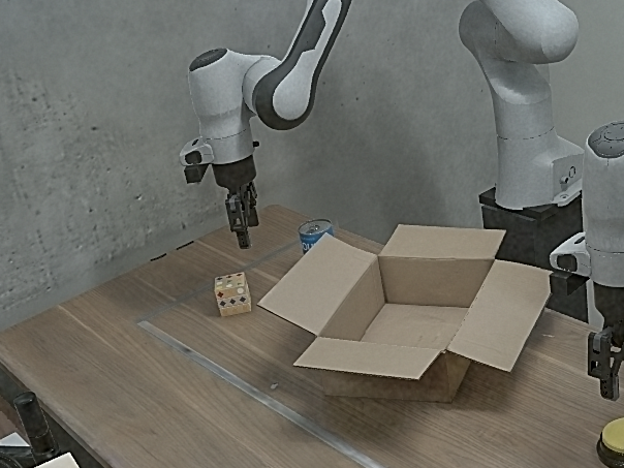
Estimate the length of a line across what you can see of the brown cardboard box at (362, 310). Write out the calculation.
Physical span ≈ 43.4 cm
Edges: (256, 305), (539, 320)
Span in pixels = √((539 - 256)² + (320 - 305)²) = 283 px
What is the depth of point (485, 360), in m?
1.49
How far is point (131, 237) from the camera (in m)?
2.20
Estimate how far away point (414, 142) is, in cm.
253.9
